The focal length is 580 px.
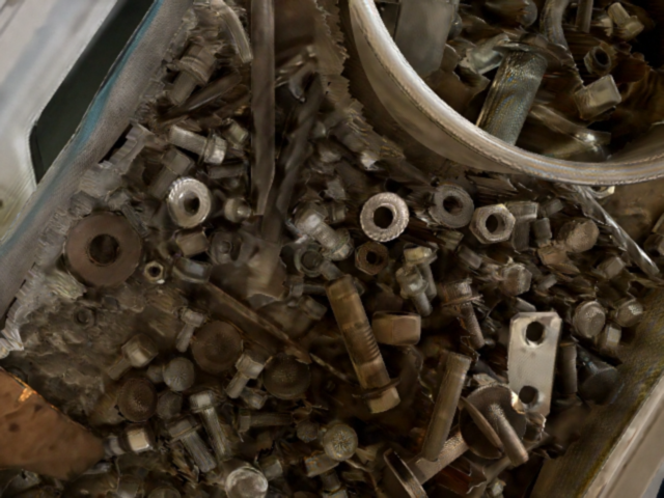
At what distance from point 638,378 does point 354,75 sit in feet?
0.560

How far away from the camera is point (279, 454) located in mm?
235

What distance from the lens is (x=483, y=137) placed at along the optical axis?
0.468 feet

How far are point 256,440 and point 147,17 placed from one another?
0.558ft

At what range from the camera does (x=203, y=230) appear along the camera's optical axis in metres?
0.237

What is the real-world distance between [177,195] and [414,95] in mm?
124

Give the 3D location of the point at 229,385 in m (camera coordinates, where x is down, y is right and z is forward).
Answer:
(0.055, -0.041, 0.232)

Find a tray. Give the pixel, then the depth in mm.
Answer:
(54, 191), 221 mm

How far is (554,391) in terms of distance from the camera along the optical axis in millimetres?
239

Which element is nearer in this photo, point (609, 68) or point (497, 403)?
point (609, 68)

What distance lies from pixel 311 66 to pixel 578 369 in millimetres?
167

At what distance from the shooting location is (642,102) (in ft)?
0.634

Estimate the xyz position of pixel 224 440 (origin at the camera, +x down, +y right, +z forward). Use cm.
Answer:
(7.9, -4.4, 23.7)

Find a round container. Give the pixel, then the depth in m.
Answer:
[480,145], 0.142 m

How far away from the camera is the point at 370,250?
0.239m

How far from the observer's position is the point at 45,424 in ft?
0.755

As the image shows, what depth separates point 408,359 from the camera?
23.2 centimetres

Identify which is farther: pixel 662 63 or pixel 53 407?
pixel 53 407
